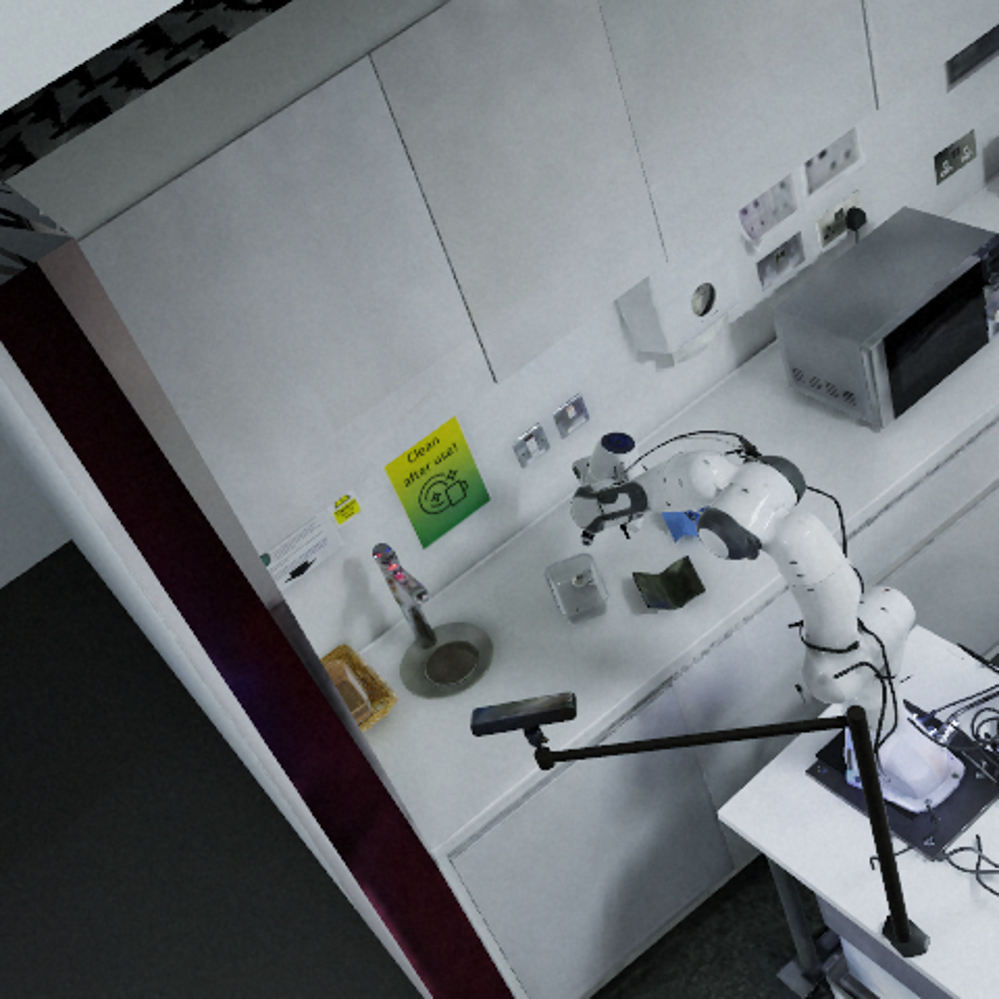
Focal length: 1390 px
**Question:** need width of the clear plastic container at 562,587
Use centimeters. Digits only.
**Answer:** 12

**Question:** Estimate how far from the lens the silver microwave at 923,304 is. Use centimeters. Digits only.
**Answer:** 303

